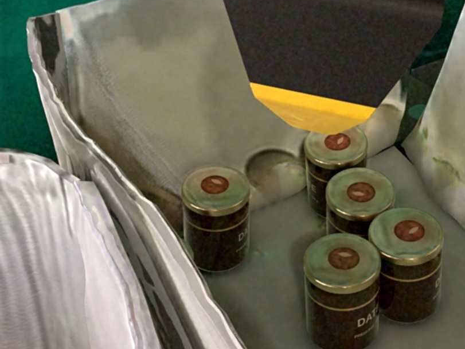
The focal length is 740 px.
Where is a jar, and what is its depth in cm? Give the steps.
Location: (403, 280)
Opposite edges: (406, 207), (406, 323)
Size in pixels = 323 − 207 = 116 px
Physical size ≈ 7.7 cm
Depth = focal length × physical size ÷ size in pixels = 740 × 7.7 ÷ 116 = 49.1 cm
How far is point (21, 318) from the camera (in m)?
0.385
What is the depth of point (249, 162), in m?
0.587
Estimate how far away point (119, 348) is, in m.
0.309
